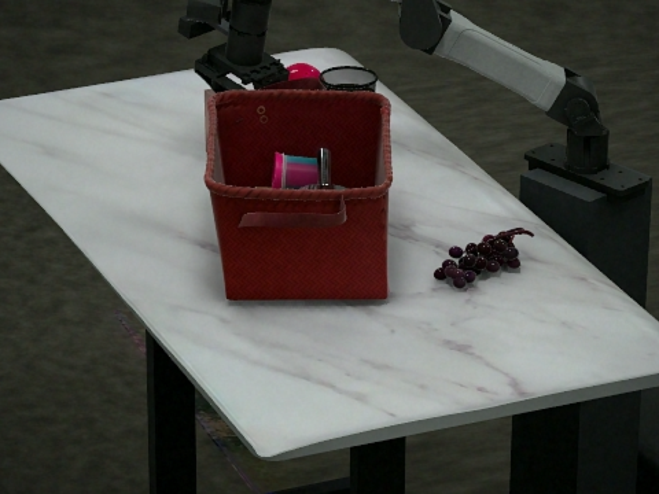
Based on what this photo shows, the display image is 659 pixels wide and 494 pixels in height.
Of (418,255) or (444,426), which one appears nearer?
(444,426)

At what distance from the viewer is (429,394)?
3.78 m

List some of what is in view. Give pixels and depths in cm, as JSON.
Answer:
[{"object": "red storage basket", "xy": [275, 231], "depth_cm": 396.9}]

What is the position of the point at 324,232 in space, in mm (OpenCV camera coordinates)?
(-6, -19, 3971)

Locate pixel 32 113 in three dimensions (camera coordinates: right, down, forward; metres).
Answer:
(-0.467, -0.210, 4.665)

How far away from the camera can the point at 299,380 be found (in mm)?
3817

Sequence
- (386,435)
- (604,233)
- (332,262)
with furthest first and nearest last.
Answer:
1. (604,233)
2. (332,262)
3. (386,435)

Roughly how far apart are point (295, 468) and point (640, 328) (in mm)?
1269

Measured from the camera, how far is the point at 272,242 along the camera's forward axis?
13.054 ft

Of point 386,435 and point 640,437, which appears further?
point 640,437

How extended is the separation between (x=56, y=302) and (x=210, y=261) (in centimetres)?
160.4

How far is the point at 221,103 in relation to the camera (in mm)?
4259

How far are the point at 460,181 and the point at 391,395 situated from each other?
71.1 centimetres

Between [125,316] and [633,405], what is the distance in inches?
54.23

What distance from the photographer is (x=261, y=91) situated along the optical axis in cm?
426.4

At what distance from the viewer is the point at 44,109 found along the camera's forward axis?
4681 millimetres

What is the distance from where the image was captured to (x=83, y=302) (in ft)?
18.75

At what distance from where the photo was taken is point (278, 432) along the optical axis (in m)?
3.69
